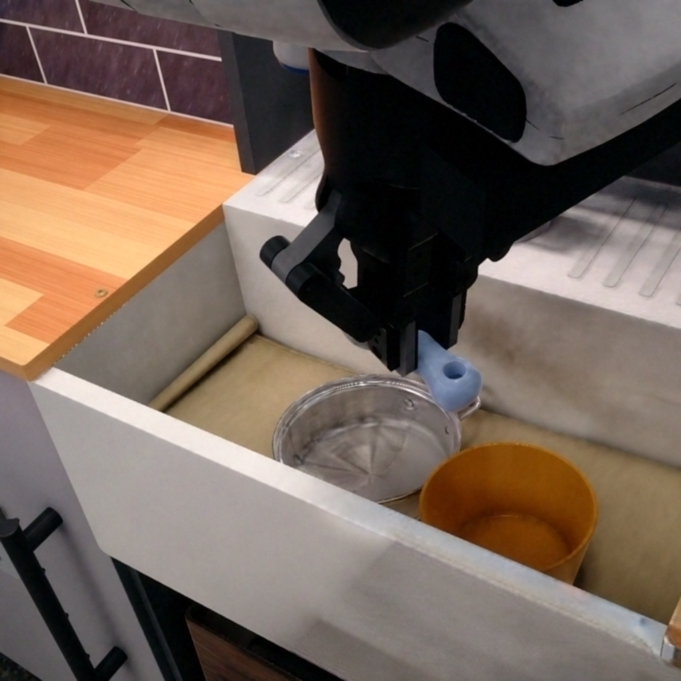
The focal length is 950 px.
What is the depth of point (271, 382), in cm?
59.7
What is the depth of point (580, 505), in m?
0.45
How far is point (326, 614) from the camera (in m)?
0.46
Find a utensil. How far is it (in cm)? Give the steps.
Location: (463, 384)
Endpoints: (428, 391), (454, 354)
Apparent size = √((454 − 428)² + (391 − 354)²) = 45 px
True size ≈ 1.9 cm
Distance from the camera = focal length × true size / apparent size = 950 × 1.9 / 45 = 40.1 cm
